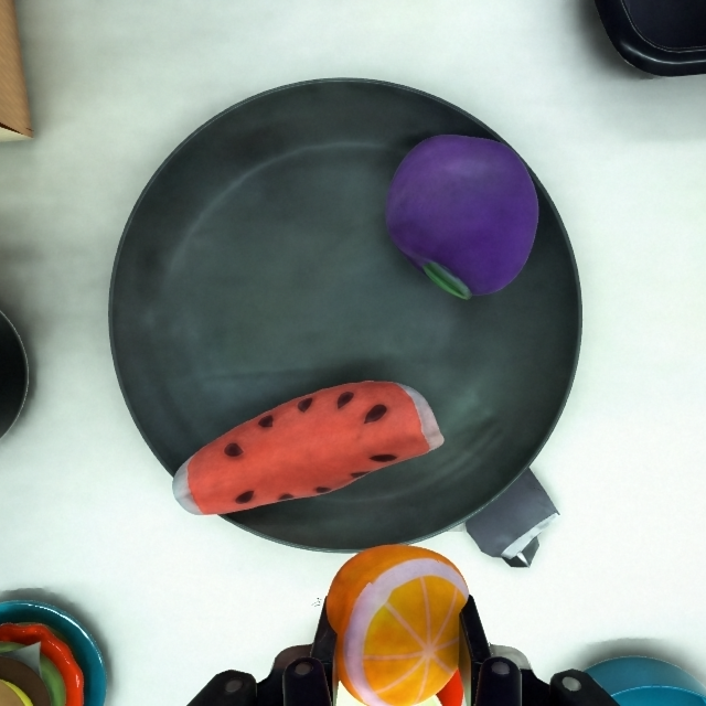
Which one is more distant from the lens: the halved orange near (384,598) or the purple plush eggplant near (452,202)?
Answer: I think the purple plush eggplant.
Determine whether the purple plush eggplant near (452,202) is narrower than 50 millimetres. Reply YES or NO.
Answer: NO
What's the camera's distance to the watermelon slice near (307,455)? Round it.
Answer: Roughly 22 centimetres.
